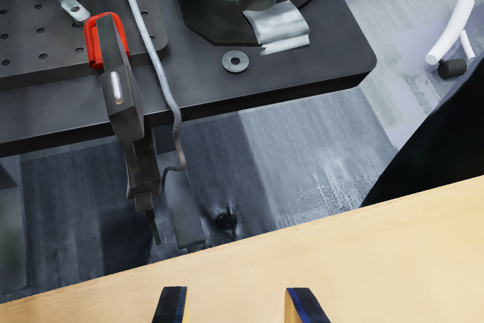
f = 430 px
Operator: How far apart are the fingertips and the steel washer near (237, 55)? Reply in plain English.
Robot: Straight-line range from the fingertips to the steel washer near (237, 55): 23.6 cm.
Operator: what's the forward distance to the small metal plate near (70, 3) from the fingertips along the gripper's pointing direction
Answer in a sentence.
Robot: Counting only the direction the gripper points, the small metal plate near (70, 3) is ahead of the jaw tips by 21.7 cm.
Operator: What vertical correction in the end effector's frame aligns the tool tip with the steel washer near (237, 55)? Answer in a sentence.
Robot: The gripper's vertical error to the steel washer near (237, 55), expressed in its own frame, is 10.5 cm up.
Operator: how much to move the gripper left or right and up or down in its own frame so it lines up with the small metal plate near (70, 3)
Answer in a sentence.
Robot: The sideways and vertical offset from the gripper's axis to the small metal plate near (70, 3) is 11.1 cm to the left and 14.3 cm up.
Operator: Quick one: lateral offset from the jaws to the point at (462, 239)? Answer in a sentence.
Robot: The TCP must translate sideways to align with the point at (462, 239), by 13.3 cm to the right.
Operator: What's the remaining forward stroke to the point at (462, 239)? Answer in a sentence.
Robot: Along the tool axis, the point at (462, 239) sits beyond the tool tip by 11.5 cm.
